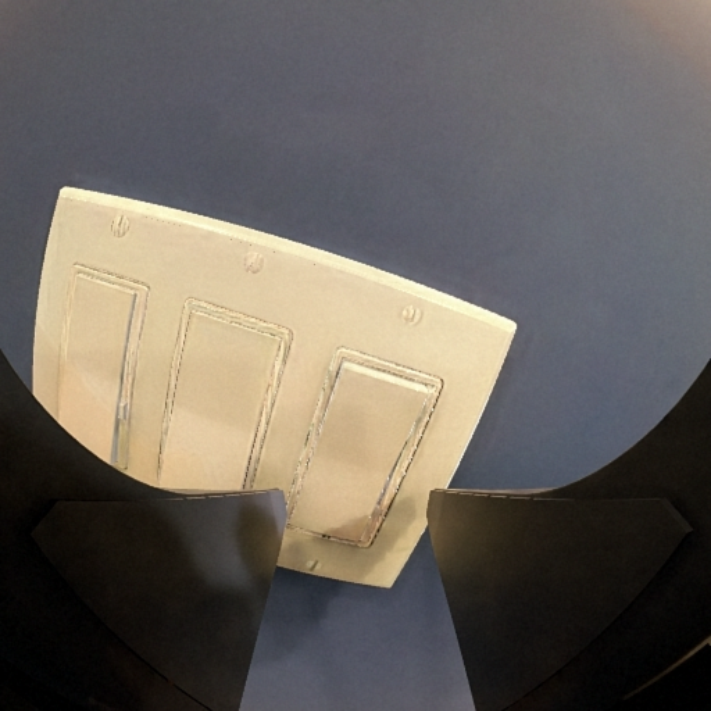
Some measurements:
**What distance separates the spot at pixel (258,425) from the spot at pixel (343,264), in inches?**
2.1

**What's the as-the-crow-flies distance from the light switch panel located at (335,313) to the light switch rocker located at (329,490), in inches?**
2.2

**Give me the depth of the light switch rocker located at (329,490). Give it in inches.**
4.3

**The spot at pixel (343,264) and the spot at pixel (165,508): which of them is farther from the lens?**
spot at pixel (343,264)

